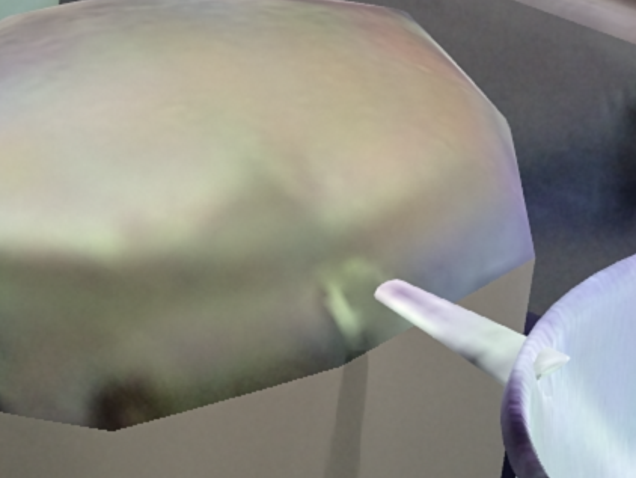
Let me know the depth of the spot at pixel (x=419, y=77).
Approx. 63.6cm
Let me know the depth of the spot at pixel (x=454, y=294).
Approx. 61.0cm
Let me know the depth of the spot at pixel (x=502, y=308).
Approx. 62.3cm
